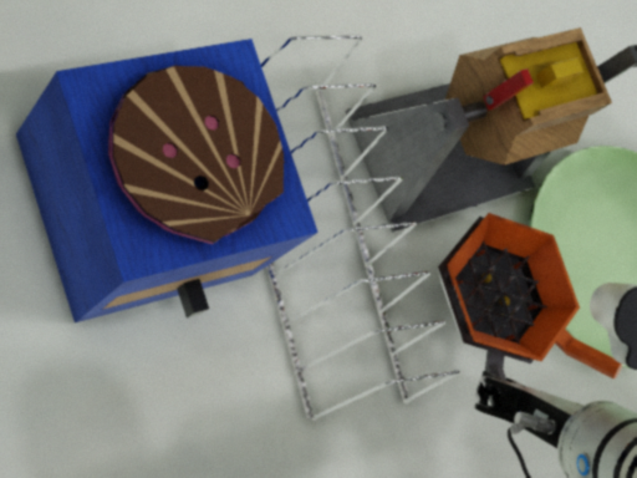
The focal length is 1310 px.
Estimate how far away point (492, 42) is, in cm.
112.3
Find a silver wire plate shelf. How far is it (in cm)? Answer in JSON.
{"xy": [358, 234], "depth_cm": 100.8}
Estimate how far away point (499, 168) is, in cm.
108.1
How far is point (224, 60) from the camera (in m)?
0.87
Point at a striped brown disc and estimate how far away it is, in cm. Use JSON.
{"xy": [241, 191], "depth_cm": 83.2}
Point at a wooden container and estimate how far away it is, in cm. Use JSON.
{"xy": [452, 146], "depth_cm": 94.8}
